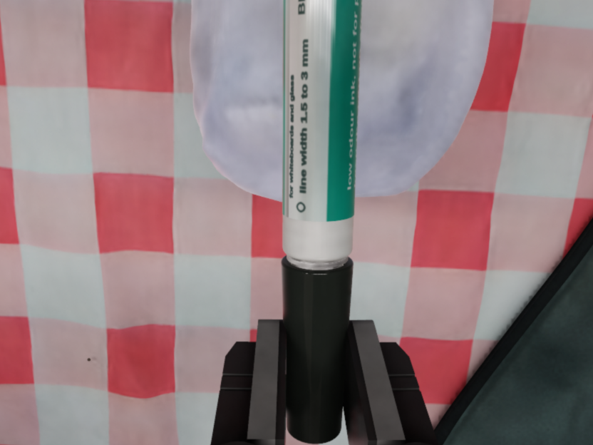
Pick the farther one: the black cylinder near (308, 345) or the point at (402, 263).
the point at (402, 263)
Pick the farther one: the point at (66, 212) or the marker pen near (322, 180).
the point at (66, 212)
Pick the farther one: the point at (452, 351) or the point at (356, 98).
the point at (452, 351)
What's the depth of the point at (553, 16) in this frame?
25.0cm
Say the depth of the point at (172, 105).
25.7cm
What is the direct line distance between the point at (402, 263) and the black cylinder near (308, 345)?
17.0cm
